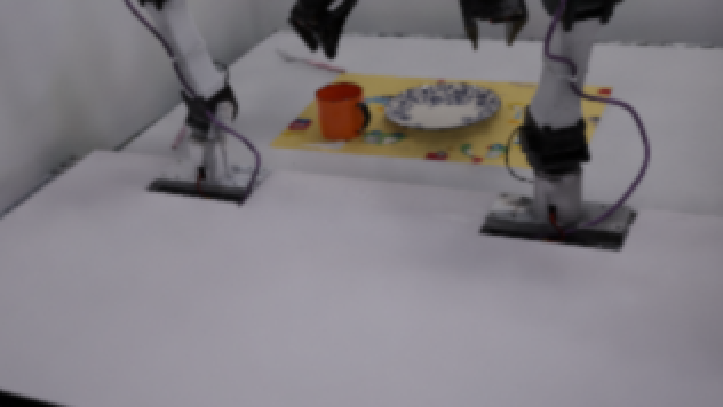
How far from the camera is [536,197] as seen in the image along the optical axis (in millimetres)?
1534

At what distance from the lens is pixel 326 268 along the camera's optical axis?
1.48m

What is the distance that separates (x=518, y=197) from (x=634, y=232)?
0.19m

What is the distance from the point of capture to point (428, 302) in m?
1.38

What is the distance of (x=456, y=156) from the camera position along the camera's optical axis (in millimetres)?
1771

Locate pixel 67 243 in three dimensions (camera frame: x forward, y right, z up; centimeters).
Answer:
(161.2, -48.5, -6.7)

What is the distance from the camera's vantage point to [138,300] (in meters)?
1.44

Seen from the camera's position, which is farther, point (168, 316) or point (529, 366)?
point (168, 316)

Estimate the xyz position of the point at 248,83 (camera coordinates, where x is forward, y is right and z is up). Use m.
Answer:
(2.182, -0.249, 0.264)

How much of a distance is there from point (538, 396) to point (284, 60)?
1.28m

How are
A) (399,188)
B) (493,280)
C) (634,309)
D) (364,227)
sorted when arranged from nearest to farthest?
(634,309)
(493,280)
(364,227)
(399,188)

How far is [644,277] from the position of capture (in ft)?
4.58

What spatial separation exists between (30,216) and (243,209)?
0.39 meters

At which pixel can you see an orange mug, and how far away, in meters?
(339,110), 1.836 meters

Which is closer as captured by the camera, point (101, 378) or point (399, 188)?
point (101, 378)

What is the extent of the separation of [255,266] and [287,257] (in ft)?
0.17

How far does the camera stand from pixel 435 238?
1.53 m

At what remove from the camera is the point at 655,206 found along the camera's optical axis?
156.4 cm
